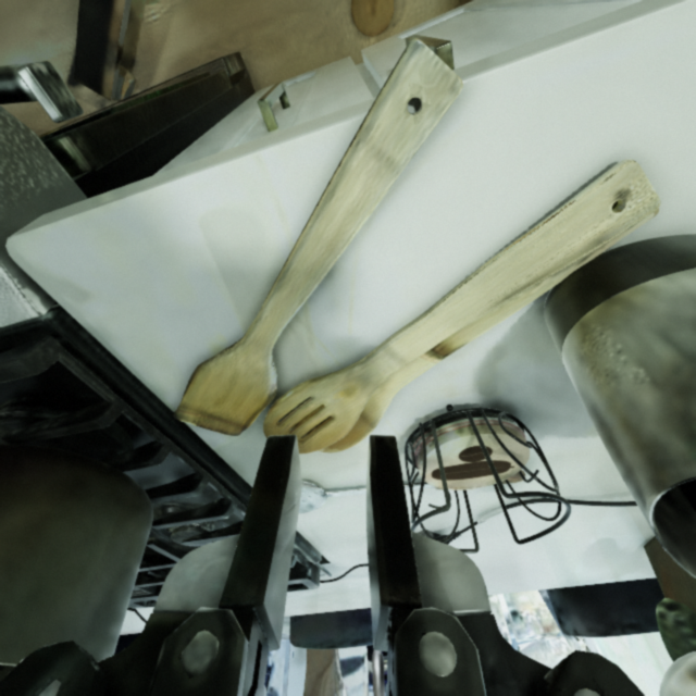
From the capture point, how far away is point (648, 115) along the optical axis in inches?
6.48

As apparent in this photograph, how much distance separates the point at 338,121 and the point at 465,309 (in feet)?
0.421

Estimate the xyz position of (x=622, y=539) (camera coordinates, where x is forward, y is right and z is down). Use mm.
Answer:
(554, 433, 302)

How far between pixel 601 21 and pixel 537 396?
0.244 m

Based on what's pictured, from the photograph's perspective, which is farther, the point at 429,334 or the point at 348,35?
the point at 348,35

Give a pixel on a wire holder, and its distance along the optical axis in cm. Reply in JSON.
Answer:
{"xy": [519, 495], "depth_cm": 23.8}

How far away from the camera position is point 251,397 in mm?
282

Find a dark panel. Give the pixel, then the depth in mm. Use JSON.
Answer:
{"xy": [89, 150], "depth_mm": 294}

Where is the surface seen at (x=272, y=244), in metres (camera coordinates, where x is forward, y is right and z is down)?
(0.201, -0.043, -0.060)

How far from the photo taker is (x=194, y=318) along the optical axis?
0.235 meters

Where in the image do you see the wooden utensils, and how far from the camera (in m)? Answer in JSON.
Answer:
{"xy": [566, 247], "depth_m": 0.192}

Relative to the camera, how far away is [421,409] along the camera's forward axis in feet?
1.018

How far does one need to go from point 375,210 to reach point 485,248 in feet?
0.231

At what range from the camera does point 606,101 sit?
160 mm

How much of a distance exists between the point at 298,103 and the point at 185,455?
44.2 cm

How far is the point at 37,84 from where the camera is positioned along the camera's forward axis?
25.6cm

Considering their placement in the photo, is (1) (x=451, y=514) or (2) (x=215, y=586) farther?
(1) (x=451, y=514)

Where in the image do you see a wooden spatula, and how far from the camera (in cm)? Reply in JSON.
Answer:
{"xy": [377, 150], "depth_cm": 16.3}

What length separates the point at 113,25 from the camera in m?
0.705

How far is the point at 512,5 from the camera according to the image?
468mm

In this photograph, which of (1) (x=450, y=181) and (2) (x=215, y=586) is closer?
(2) (x=215, y=586)

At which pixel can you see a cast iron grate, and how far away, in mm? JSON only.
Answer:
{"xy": [104, 413], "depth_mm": 257}
